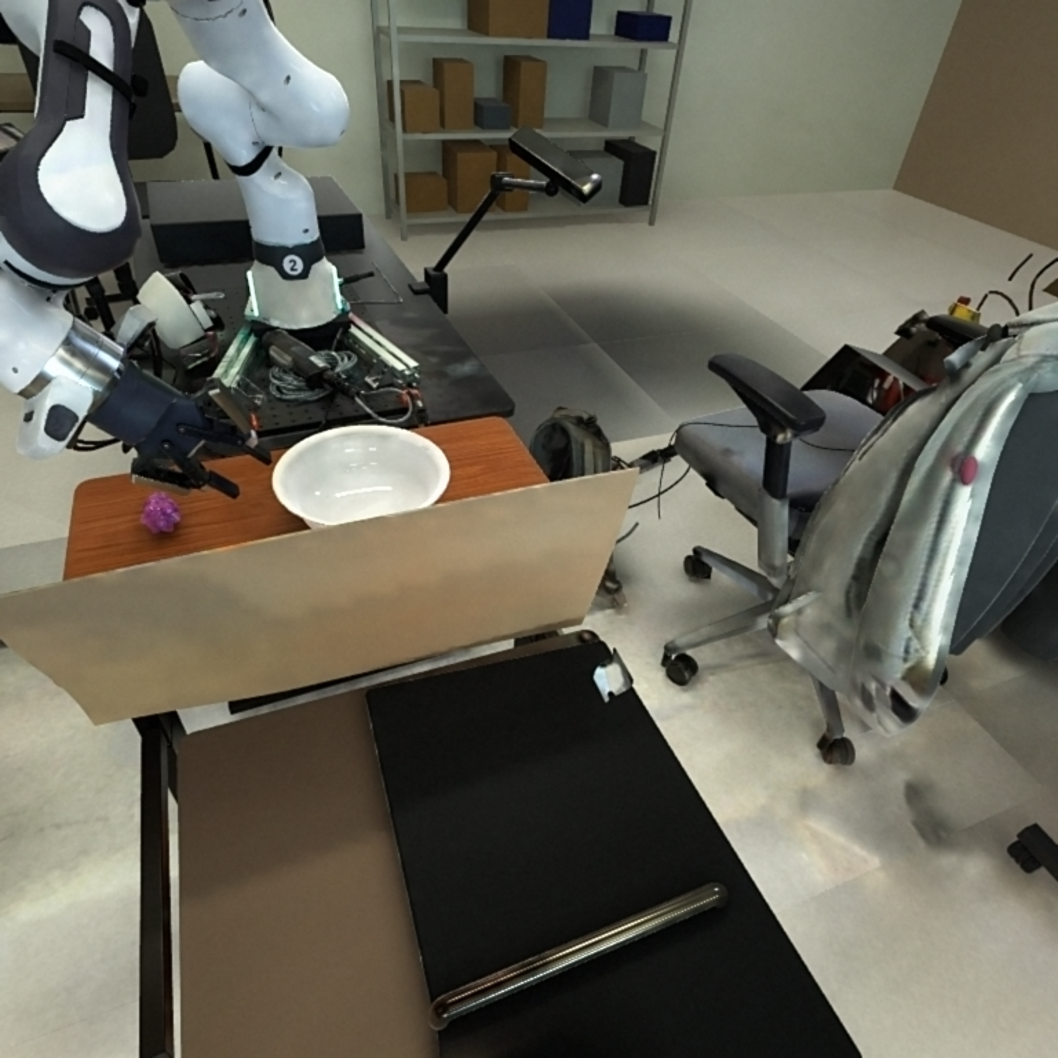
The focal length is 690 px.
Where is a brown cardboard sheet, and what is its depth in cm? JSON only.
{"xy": [343, 583], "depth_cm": 68.6}
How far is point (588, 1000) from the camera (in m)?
0.582
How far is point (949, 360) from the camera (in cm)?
93.4
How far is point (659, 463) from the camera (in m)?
2.320
